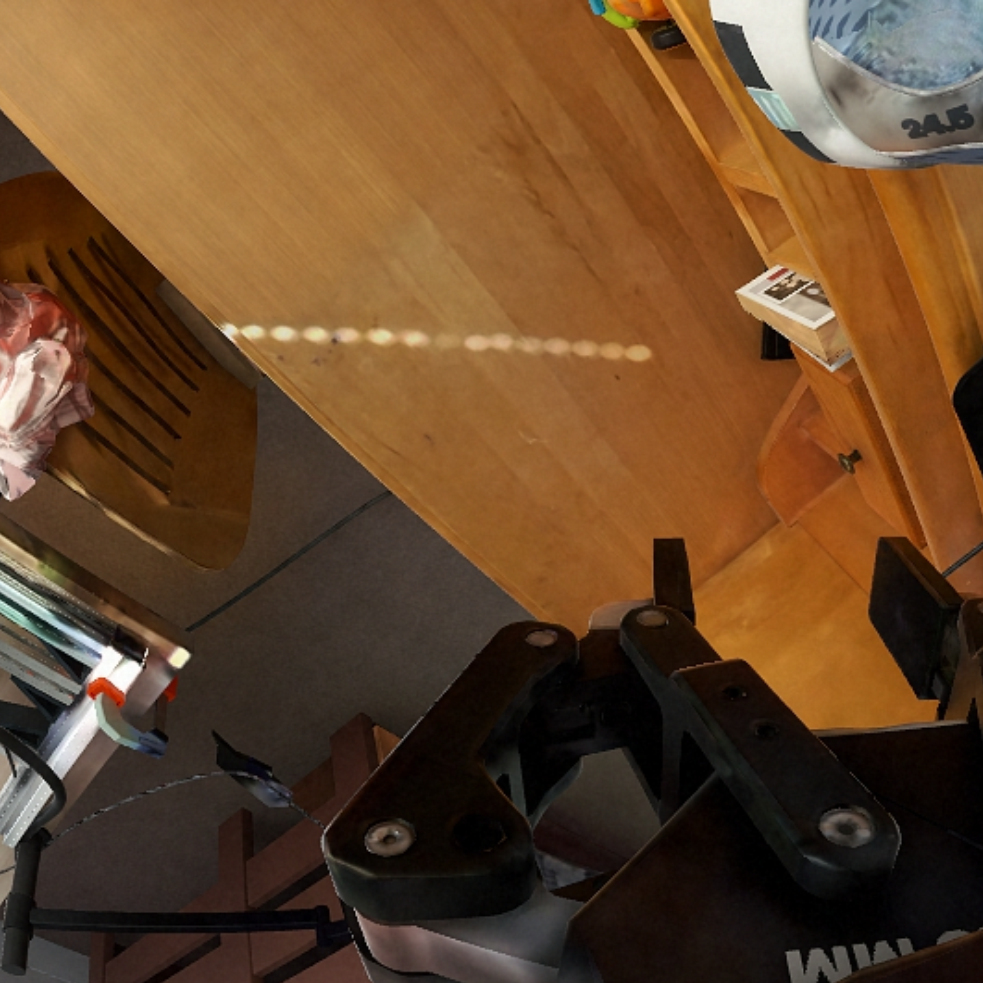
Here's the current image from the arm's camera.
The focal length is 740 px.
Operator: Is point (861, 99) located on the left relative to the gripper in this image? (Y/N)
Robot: N
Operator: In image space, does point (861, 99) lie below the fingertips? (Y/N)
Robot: N
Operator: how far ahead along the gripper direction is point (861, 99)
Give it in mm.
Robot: 10
